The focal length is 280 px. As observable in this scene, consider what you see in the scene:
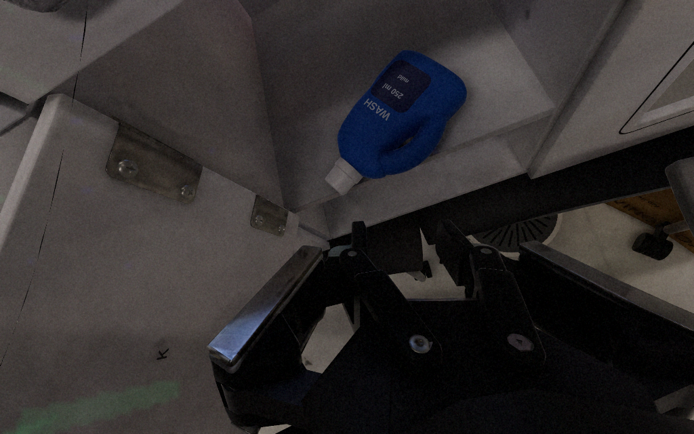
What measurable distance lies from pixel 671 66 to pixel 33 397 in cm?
36.5

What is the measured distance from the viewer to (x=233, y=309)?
7.73 inches

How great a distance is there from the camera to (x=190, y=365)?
0.167 metres

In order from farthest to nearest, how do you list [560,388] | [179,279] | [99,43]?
[179,279]
[99,43]
[560,388]

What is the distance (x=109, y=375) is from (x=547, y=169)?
0.380m

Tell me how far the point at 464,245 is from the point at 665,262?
2.724 ft

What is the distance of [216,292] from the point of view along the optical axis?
18.1 cm

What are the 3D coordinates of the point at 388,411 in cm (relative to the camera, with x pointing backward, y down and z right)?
(-6.2, 4.3, 0.9)

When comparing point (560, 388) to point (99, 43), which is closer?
point (560, 388)

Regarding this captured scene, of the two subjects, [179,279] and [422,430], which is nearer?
[422,430]

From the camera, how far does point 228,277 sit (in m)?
0.190

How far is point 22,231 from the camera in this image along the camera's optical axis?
0.099 m

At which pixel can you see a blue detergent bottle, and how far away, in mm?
[425,104], 210 mm

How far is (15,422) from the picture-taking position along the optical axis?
0.101 m

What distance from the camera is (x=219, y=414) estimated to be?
191 mm

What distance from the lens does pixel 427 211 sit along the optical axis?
1.361 feet

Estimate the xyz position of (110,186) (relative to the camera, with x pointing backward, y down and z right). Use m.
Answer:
(-0.122, -0.013, -0.103)
